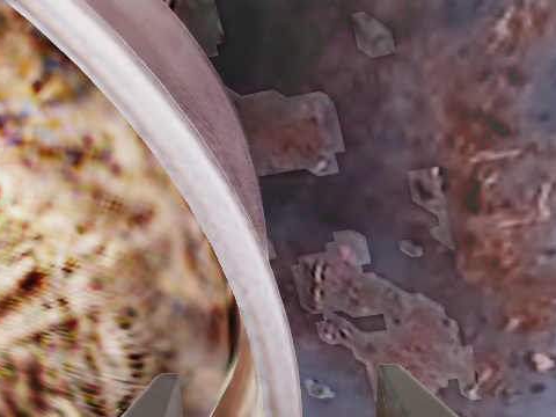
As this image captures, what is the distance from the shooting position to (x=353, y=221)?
0.22 metres

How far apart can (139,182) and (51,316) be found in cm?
3.2

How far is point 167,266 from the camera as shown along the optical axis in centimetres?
12.9

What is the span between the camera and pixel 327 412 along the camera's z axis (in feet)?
0.83

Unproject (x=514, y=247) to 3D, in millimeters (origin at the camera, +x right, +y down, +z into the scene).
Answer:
(66, 11, 216)

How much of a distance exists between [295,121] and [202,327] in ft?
0.28

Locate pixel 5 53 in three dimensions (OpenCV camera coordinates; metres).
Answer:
(-0.042, -0.024, 0.119)

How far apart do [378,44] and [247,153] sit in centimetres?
6.5

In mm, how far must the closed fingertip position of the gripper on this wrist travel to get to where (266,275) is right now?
26

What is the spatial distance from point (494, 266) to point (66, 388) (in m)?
0.13

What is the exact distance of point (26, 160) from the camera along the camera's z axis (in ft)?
0.41

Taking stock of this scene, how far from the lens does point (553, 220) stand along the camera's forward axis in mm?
211

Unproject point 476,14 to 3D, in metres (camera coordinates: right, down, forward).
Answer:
(0.048, -0.047, 0.189)

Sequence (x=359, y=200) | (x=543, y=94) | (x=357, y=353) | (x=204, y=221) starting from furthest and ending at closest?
(x=357, y=353), (x=359, y=200), (x=543, y=94), (x=204, y=221)

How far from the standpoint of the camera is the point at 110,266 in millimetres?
130

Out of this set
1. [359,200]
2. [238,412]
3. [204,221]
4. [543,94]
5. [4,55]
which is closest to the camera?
[204,221]

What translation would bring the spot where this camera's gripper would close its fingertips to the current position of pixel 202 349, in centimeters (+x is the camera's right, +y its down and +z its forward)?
(-1.4, -0.4, 2.1)

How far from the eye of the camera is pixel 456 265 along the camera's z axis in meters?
0.22

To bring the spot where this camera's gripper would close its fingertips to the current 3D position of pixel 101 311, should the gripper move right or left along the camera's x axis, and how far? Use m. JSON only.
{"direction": "left", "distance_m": 0.031}

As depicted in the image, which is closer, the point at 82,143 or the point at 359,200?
the point at 82,143

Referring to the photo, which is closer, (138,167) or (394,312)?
(138,167)

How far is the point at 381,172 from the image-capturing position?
0.21m

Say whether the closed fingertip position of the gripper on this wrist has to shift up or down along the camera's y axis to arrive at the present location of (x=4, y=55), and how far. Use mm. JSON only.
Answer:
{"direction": "up", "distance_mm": 53}

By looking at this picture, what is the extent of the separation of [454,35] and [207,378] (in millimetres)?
106

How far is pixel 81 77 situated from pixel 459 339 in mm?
154

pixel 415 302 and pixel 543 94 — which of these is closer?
pixel 543 94

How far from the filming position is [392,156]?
8.23 inches
